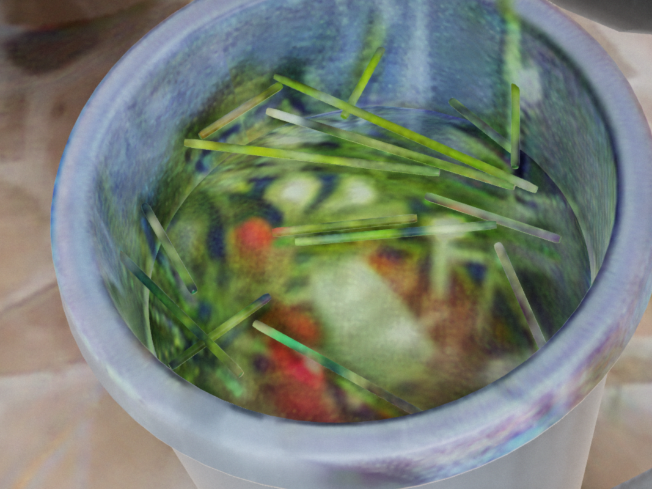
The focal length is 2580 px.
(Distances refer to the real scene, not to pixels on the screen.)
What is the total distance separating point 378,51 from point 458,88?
4.1 cm

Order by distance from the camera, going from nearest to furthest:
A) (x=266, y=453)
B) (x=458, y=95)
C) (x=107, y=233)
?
(x=266, y=453) < (x=107, y=233) < (x=458, y=95)

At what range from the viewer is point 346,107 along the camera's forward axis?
1.156 m

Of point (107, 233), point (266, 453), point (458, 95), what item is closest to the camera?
point (266, 453)

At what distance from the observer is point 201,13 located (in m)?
1.144

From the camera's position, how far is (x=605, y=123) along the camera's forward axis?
3.582ft

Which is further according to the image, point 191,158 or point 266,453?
point 191,158

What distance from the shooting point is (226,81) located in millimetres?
1168

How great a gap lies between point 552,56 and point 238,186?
157mm

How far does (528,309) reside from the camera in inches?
42.99

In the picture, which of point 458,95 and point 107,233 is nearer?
point 107,233

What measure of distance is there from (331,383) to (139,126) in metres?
0.144

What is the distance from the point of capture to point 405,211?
1133mm

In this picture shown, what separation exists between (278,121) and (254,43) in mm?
56

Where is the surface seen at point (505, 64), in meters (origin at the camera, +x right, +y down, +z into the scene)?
(0.080, -0.080, 1.151)

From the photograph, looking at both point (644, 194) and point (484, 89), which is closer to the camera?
point (644, 194)

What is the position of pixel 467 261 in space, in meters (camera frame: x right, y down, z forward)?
(0.061, 0.007, 1.121)

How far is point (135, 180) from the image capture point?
3.756ft

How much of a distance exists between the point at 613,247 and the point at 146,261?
22.9cm

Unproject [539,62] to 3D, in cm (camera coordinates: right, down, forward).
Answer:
(9.4, -8.0, 113.0)

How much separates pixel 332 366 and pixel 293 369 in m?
0.028

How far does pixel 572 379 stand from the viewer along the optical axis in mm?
1030

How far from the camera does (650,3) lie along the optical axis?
48.0 centimetres
